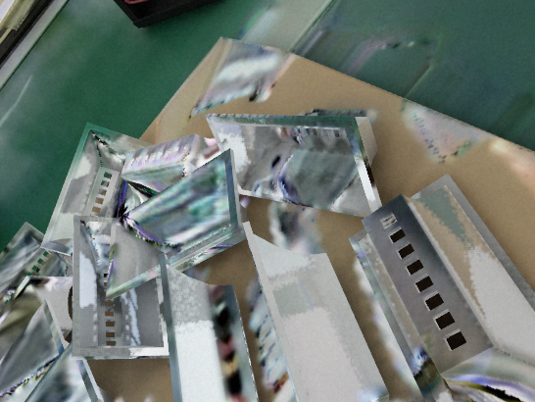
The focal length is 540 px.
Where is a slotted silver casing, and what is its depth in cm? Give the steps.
Position in the image: (479, 259)
Edges: (393, 334), (521, 273)
Size in the image = sqrt((521 - 393)^2 + (334 - 273)^2) = 142 px
Physical size: about 3.4 cm
Depth = focal length * physical size / size in the image = 540 * 3.4 / 142 = 12.9 cm
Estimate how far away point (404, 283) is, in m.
0.123
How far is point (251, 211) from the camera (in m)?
0.198
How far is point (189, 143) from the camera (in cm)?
20.8
